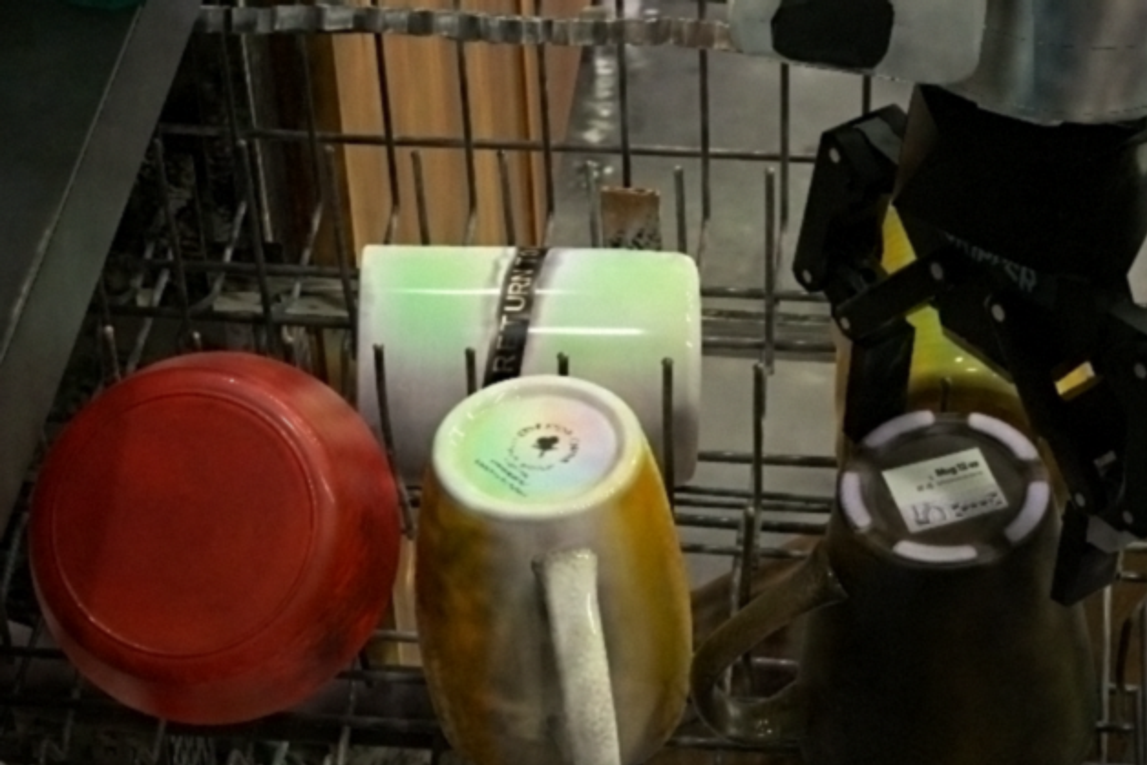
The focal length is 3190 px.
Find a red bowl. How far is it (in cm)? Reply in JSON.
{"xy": [207, 596], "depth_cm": 97.2}
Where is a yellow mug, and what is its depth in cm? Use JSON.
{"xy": [505, 539], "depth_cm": 94.4}
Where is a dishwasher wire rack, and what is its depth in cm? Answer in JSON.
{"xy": [196, 294], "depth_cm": 129.7}
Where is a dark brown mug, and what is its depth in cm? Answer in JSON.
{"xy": [928, 526], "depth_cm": 94.8}
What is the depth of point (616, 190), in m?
1.239
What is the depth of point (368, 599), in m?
1.002
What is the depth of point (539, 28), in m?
1.116
